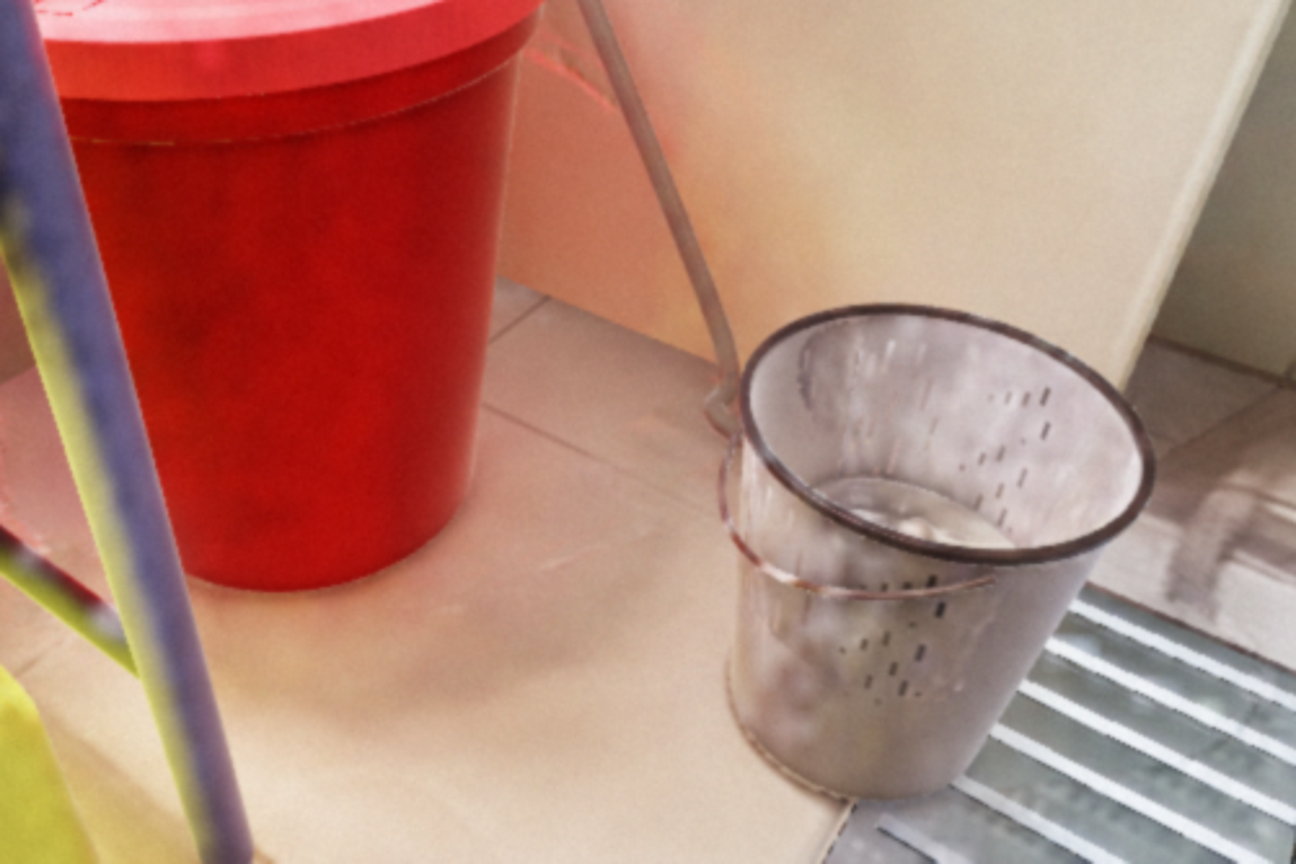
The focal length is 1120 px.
To fit around the small waste bucket at (1017, 441), the fingers should spread 9.7 inches.
The longest visible dimension of the small waste bucket at (1017, 441) is 14.5 inches.
From the lens, the small waste bucket at (1017, 441) is about 33.6 inches away.
